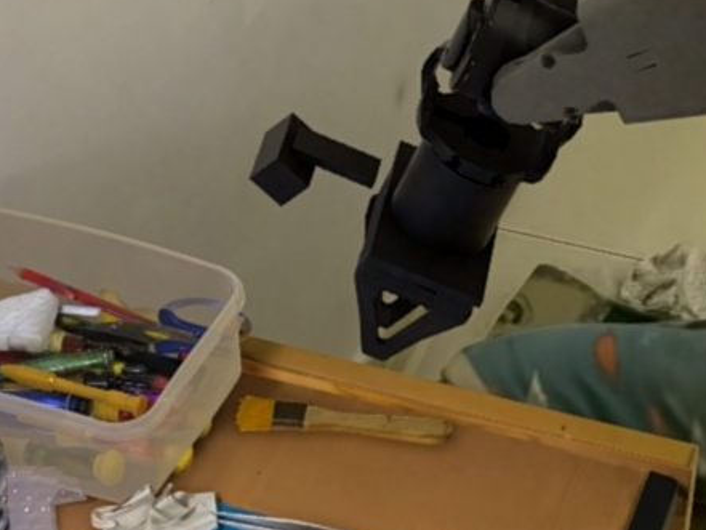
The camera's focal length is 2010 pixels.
### what is distance of the point at (304, 527) to the camera
In mm, please.
1125 millimeters

### what is distance of the off-white cloth at (189, 517) to the camera
In mm, please.
1130 millimeters

### what is distance of the translucent plastic packaging at (21, 503) to the camera
In mm, please.
1139 millimeters

### what is distance of the point at (162, 490) to the camera
In mm, please.
1161 millimeters

### what is distance of the wooden brush at (277, 409) to the camera
In mm, please.
1199 millimeters

### what is distance of the point at (615, 40) to the camera
In mm, please.
952 millimeters

